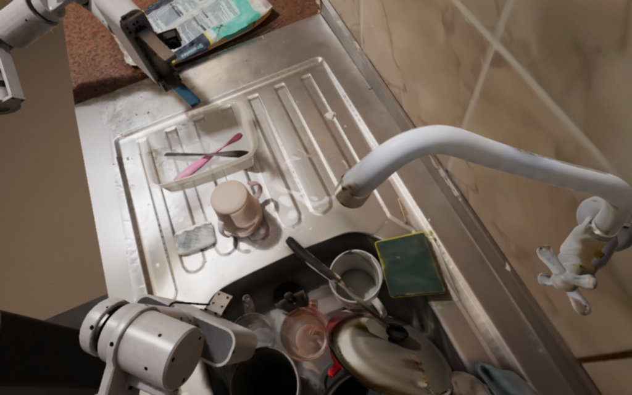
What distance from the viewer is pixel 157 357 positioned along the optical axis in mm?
359

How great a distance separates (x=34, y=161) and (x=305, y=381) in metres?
1.944

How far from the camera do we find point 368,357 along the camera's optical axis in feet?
1.979

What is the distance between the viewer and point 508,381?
0.581 meters

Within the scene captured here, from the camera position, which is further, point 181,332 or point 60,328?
point 60,328

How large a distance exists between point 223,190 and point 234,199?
28 mm

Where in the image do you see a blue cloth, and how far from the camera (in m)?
[498,381], 0.580 m

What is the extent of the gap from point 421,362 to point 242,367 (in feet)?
0.910

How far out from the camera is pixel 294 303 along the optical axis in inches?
30.68

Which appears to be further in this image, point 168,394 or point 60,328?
point 60,328

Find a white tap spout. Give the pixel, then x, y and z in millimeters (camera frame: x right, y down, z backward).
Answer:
(401,144), at (54, -34, -254)

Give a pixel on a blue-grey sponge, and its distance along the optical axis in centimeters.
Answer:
(191, 238), 75.4 centimeters

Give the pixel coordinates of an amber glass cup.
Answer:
(294,332)

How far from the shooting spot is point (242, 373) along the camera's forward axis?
64.2 cm

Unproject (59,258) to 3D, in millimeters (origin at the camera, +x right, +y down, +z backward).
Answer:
(-1111, 263, -1753)

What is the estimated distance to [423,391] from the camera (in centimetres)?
58.1

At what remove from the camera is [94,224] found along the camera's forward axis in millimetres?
1811

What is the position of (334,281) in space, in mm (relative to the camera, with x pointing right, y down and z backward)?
(32, 142, -684)

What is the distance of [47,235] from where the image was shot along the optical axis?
1.810m

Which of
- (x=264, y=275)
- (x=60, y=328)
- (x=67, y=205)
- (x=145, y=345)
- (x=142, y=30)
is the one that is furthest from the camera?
(x=67, y=205)

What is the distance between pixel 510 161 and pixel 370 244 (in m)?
0.512

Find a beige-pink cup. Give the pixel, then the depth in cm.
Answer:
[237,201], 68.3 cm
